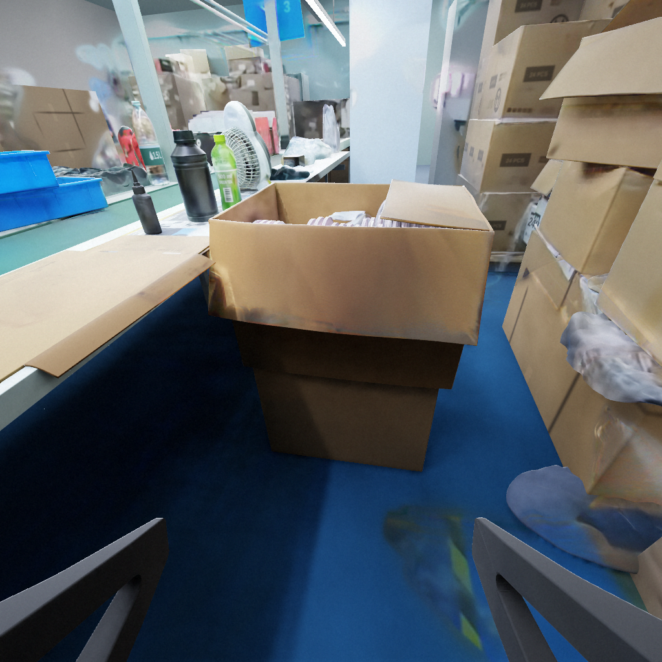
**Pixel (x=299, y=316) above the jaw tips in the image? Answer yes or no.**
Yes.

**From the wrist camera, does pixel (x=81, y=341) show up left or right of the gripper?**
Left.

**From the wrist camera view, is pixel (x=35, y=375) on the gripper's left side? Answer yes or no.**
Yes.

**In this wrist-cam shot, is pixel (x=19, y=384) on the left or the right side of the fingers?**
Left.

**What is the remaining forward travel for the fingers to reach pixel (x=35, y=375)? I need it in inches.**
Approx. 10.2 inches.

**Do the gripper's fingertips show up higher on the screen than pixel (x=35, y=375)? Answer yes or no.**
No.

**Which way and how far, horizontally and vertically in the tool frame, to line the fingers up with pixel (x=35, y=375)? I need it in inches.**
Left: 13.2 inches / down: 1.4 inches.

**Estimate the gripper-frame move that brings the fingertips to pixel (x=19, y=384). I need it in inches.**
Left: 13.4 inches / down: 1.6 inches / forward: 9.6 inches.

